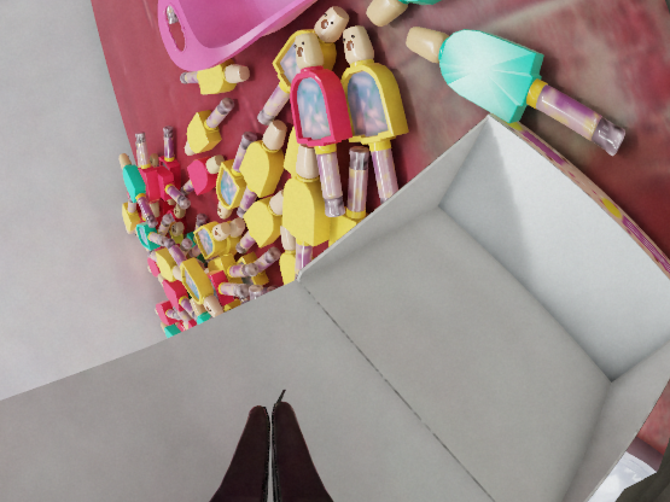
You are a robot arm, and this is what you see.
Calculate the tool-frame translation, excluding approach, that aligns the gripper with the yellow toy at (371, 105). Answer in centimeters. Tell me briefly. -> Go 8.8 cm right and 4.1 cm up.
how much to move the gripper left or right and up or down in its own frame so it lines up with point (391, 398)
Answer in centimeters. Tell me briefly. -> Go 6.0 cm right and 7.2 cm down.
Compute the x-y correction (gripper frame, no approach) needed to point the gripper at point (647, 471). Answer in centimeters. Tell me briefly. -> The gripper should go 32.8 cm right and 18.6 cm down.
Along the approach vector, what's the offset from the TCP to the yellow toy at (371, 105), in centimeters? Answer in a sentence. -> In the pointing direction, the distance still to close between the jaws and the yellow toy at (371, 105) is 30.2 cm.
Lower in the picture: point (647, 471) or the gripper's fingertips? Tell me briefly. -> Point (647, 471) is lower in the picture.
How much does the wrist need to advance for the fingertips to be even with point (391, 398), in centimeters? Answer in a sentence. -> The fingertips would come level with point (391, 398) after a forward move of 6.4 cm.
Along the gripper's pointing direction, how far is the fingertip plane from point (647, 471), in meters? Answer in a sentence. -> For the fingertips to be even with point (647, 471), the arm must advance 0.013 m.
